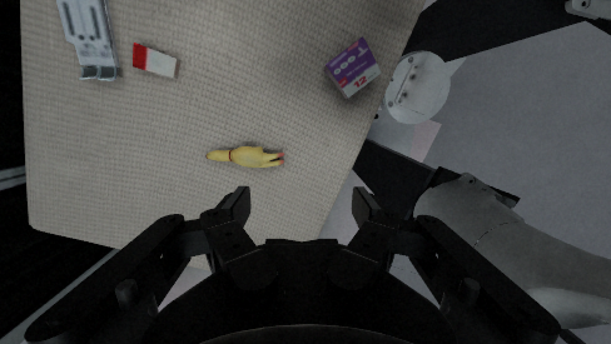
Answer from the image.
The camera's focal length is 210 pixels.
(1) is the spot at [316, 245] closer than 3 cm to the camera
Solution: No
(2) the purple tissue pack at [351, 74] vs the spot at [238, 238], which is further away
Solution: purple tissue pack at [351, 74]
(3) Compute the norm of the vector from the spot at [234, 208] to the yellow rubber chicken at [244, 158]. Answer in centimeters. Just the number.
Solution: 27.6
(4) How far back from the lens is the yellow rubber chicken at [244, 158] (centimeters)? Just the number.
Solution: 37.9
